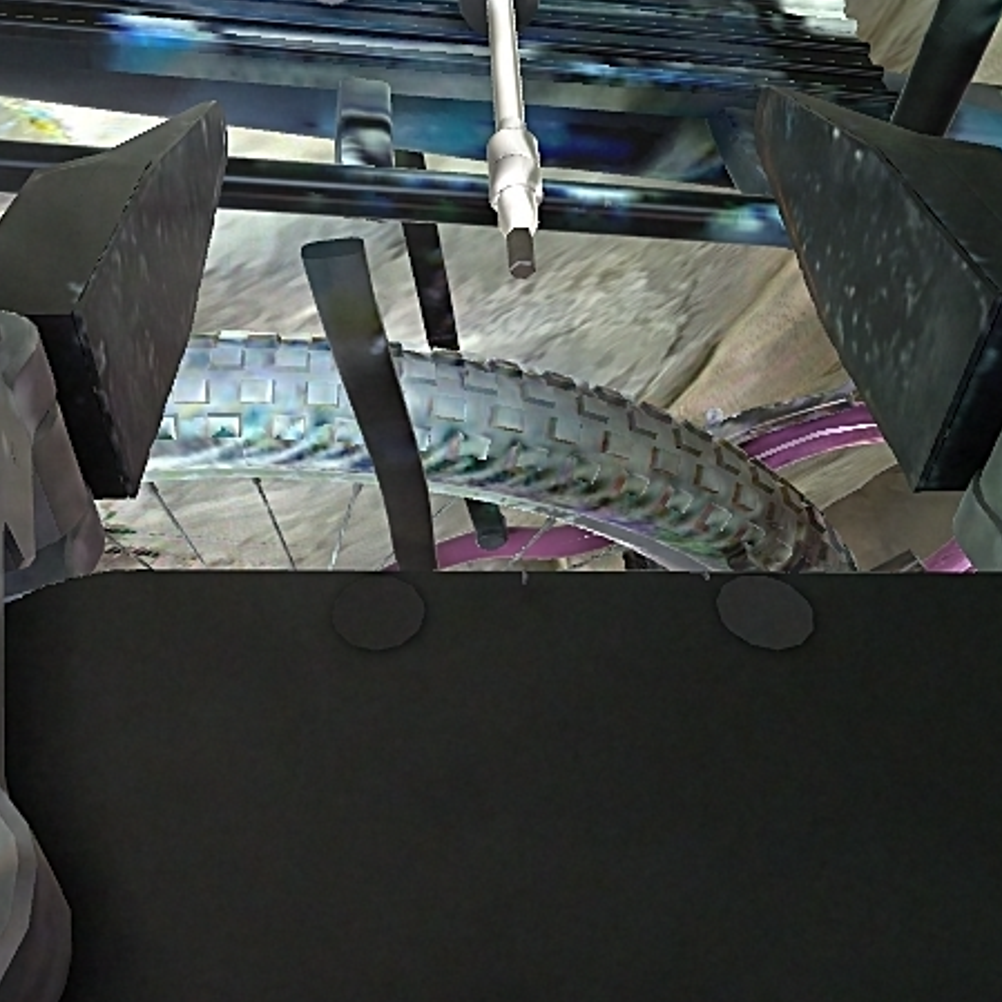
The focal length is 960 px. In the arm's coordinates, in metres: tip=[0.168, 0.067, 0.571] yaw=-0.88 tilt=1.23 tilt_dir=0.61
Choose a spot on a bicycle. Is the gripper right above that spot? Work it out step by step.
Bicycle: pixel (409, 34)
Going straight down, the gripper lands at: (266, 766)
Offset right in the picture ≈ 0.000 m
Offset up in the picture ≈ 0.085 m
Picture right, in the arm's axes = (cos(yaw), sin(yaw)) = (cos(-0.88), sin(-0.88)) = (0.637, -0.771)
Picture up, in the arm's axes = (-sin(yaw), cos(yaw)) = (0.771, 0.637)
Move = offset right × picture right + offset up × picture up = 0.000 × (0.637, -0.771) + 0.085 × (0.771, 0.637) = (0.066, 0.054) m
Target = tip + move = (0.168, 0.067) + (0.066, 0.054) = (0.234, 0.121) m
Length of the move = √(0.066² + 0.054²) = 0.085 m
Lined up (within 0.02 m)? 0.085 ≥ 0.02, so no
